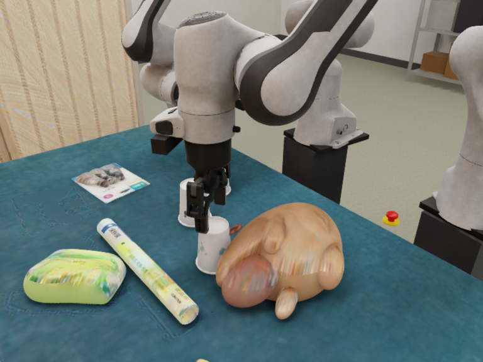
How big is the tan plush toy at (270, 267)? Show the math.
Actual span ≈ 23.6 cm
Edges: (223, 297), (336, 226)
Span in the image = √((336 - 223)² + (297 - 226)²) = 133 px
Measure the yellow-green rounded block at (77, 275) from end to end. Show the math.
Actual span ≈ 15.8 cm
Edges: (25, 274), (124, 277)
Span in the image = √((124 - 25)² + (277 - 274)²) = 99 px
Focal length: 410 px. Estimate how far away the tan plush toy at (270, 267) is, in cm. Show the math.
Depth = focal length × actual span / span in the image = 410 × 23.6 / 133 = 72.8 cm
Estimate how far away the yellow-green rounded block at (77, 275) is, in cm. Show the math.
Depth = focal length × actual span / span in the image = 410 × 15.8 / 99 = 65.4 cm
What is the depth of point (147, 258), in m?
0.74
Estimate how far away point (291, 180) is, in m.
1.06
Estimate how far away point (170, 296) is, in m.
0.66
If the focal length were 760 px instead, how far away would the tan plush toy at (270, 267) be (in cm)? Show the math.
Depth = focal length × actual span / span in the image = 760 × 23.6 / 133 = 134.9 cm
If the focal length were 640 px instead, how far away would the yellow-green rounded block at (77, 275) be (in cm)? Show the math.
Depth = focal length × actual span / span in the image = 640 × 15.8 / 99 = 102.1 cm
